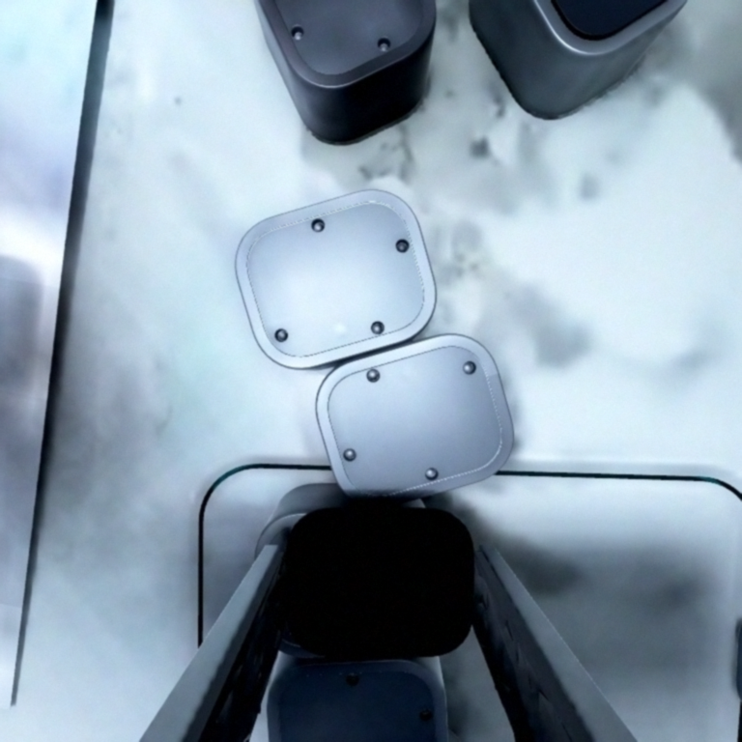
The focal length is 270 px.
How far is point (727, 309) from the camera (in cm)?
10.5
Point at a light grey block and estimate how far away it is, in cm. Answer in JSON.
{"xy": [349, 254], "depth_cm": 8.5}
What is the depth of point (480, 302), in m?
0.105
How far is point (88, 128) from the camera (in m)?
0.104
